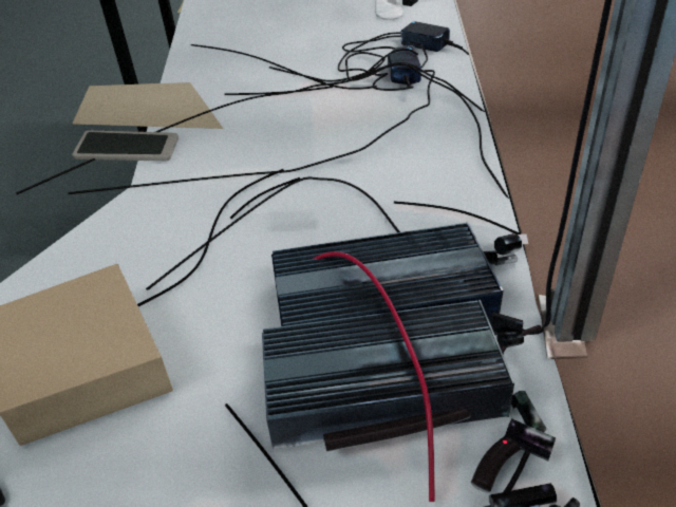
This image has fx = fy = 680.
Of the power brick at [413, 77] and the carton at [70, 379], the shallower in depth is the carton.
Of the point at [231, 185] and the point at [545, 361], the shallower in depth is the point at [545, 361].
Of the point at [632, 280] and the point at [395, 388], the shallower in depth is the point at [395, 388].
Of the point at [319, 157] and the point at [426, 395], the shallower in depth is the point at [426, 395].
Looking through the camera, the point at [423, 130] is about 106.6 centimetres away.
The direct distance between the carton at [70, 379] and the point at [426, 395] works out to 33.9 centimetres.
